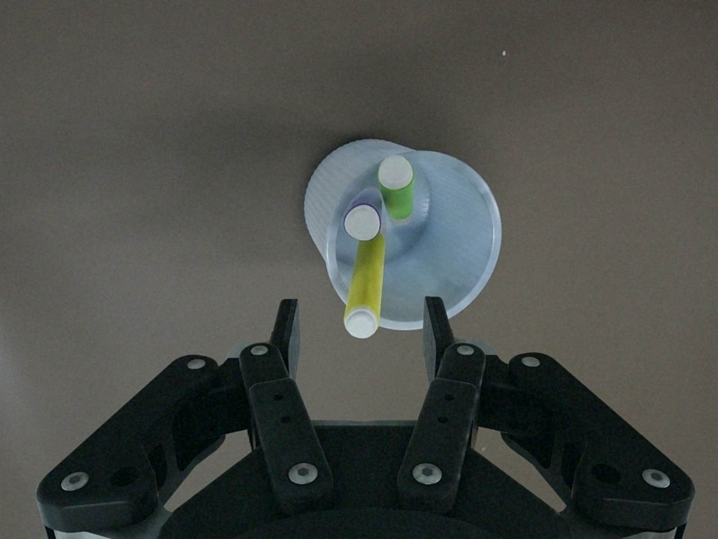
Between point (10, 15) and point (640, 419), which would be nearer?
point (10, 15)

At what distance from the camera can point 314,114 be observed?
13.78 inches

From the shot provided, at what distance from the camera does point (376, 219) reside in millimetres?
237

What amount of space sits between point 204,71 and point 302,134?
0.065 metres

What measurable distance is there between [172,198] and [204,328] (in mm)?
86

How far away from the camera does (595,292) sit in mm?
440

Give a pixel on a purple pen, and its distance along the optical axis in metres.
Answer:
[359,226], 0.235 metres

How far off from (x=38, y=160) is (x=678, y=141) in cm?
41.6

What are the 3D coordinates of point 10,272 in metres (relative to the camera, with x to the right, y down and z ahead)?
(-0.201, 0.002, 0.337)

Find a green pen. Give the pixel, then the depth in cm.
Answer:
(391,169), 24.0 cm

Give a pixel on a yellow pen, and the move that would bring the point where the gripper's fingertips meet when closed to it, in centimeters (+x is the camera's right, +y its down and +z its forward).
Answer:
(359, 296), offset (-0.1, -0.6, 4.2)

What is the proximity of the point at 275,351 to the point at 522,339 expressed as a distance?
307 millimetres

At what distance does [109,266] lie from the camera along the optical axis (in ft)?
1.146

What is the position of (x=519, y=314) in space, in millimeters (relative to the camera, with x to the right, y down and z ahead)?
(118, 33, 430)

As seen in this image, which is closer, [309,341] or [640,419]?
[309,341]

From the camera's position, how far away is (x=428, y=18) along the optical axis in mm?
349

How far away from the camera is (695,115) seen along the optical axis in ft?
1.356

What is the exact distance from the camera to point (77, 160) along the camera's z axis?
327 millimetres

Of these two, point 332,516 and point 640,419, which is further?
point 640,419

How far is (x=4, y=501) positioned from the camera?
1.245 ft
